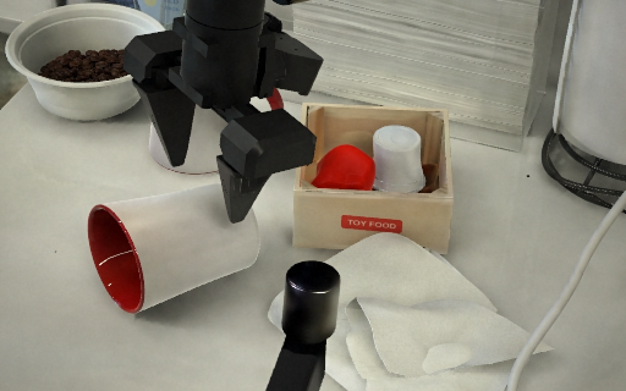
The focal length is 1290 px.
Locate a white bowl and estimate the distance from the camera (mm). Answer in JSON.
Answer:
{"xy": [93, 103], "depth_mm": 1216}

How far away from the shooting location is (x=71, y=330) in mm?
1010

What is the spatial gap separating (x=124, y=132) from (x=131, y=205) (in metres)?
0.241

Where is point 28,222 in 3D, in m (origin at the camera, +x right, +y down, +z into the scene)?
(-0.245, 0.024, 1.115)

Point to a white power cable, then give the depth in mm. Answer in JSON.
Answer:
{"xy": [523, 354], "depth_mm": 915}

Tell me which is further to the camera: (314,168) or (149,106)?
(314,168)

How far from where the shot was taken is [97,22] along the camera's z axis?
51.32 inches

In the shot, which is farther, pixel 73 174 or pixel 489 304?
pixel 73 174

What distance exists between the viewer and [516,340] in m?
0.983

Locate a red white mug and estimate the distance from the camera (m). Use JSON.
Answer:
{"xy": [135, 247], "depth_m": 0.974}

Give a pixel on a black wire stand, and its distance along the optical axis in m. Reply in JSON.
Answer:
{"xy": [548, 165], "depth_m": 1.184}

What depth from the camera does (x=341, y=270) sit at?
1.042m

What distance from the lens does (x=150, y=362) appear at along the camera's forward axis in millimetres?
985

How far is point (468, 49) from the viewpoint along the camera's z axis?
1200 mm

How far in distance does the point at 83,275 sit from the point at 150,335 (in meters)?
0.093

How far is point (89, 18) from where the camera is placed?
1301 mm

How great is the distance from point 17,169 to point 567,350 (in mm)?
518

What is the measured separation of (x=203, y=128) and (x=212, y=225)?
0.162m

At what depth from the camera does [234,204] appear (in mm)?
973

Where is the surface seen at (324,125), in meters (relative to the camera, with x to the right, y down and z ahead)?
(0.011, -0.064, 1.174)

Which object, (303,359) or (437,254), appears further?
(437,254)
